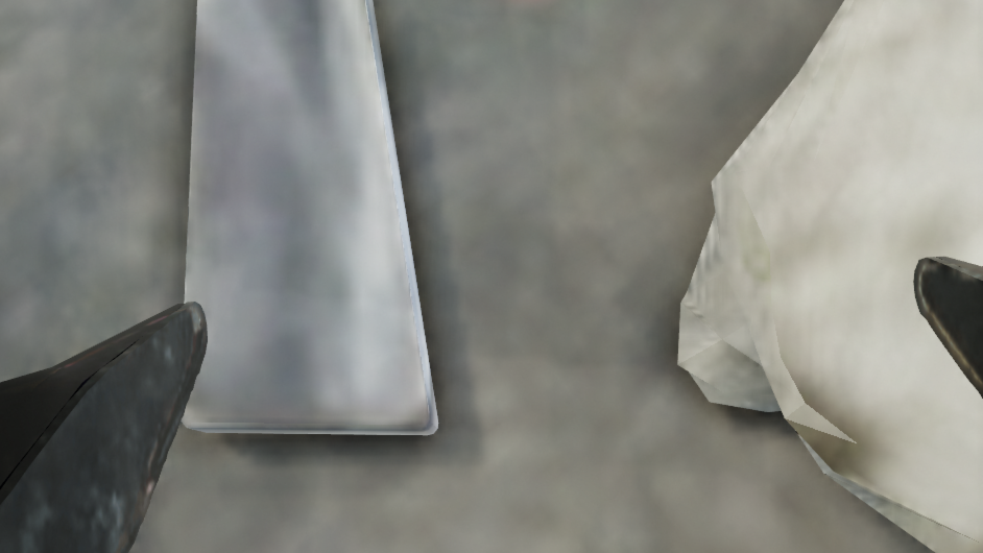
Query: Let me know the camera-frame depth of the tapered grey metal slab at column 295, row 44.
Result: The camera is 233mm from the tapered grey metal slab at column 295, row 44.
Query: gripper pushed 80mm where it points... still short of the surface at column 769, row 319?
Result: Nope.
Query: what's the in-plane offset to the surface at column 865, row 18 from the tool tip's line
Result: Shift 71mm to the right and 28mm up.
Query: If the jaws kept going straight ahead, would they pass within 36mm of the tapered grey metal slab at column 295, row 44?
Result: Nope.
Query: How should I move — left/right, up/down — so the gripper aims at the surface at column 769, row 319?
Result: Jog 47mm to the right and 25mm down.
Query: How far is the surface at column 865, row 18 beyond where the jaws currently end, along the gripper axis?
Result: About 70mm along the axis.
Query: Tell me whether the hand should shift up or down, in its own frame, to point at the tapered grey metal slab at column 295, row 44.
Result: For pointing at the tapered grey metal slab at column 295, row 44, the required vertical shift in the gripper's frame is up.
